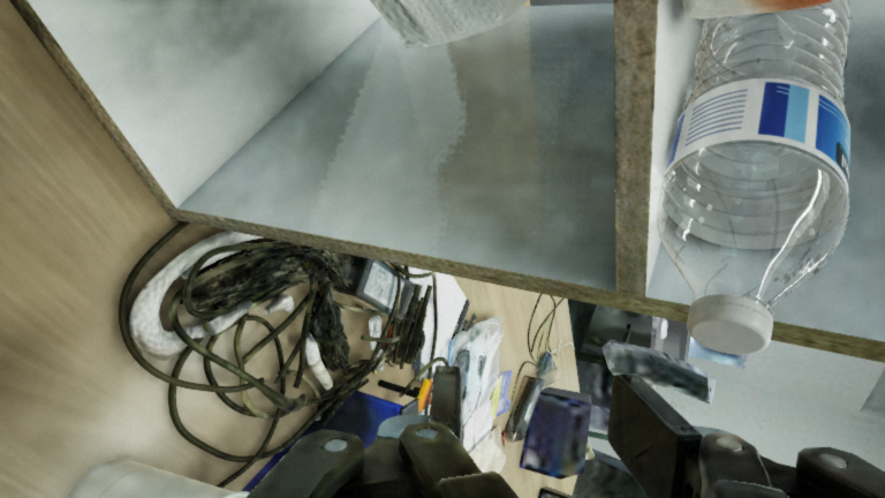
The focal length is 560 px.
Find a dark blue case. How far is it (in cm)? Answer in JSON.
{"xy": [551, 435], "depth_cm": 129.8}
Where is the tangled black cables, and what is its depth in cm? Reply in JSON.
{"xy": [257, 278], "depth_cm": 44.7}
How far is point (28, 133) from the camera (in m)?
0.305
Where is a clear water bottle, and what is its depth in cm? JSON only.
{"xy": [733, 204], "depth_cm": 19.4}
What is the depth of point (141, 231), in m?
0.373
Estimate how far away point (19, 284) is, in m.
0.313
